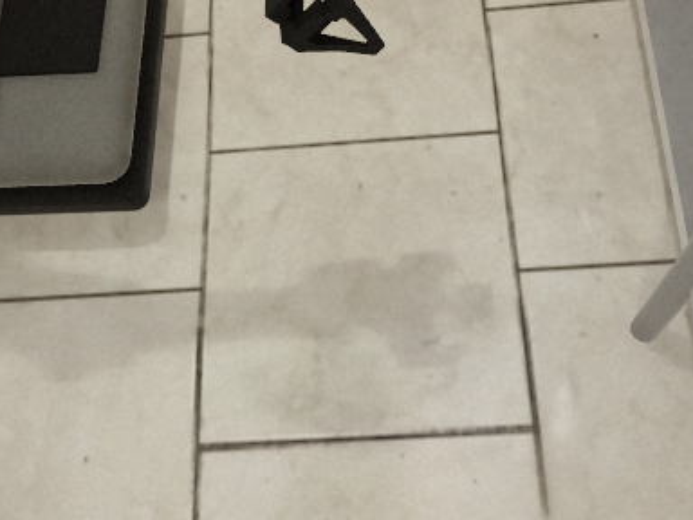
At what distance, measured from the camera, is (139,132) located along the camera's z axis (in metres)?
1.259

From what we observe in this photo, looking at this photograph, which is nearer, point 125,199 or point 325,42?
point 325,42

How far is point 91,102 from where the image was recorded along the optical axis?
3.860 ft

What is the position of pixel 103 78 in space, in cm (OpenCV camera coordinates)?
(-33.0, -24.6, 119.2)

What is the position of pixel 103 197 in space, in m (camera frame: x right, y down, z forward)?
(-0.341, -0.087, 1.230)

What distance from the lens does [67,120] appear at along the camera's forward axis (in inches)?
46.00

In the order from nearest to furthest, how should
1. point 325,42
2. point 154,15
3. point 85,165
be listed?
point 325,42 < point 85,165 < point 154,15

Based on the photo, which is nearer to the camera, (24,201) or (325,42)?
(325,42)

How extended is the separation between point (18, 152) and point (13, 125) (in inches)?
1.60

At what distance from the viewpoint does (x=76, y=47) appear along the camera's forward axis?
3.949 ft

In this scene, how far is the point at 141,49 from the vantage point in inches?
50.23

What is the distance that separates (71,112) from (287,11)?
543 mm

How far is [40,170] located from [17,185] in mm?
57

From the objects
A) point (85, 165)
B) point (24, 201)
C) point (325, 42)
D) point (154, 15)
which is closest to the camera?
point (325, 42)

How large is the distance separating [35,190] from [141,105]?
0.193m

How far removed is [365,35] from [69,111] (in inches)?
22.52

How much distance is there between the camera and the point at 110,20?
4.030ft

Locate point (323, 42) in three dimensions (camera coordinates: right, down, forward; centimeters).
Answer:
(-1.9, -18.6, 75.2)

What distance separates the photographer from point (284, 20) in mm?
744

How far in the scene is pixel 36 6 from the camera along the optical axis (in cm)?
123.6

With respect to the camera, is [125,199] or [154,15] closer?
[125,199]

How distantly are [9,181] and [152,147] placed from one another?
0.206m

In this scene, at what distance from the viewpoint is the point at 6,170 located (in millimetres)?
1172
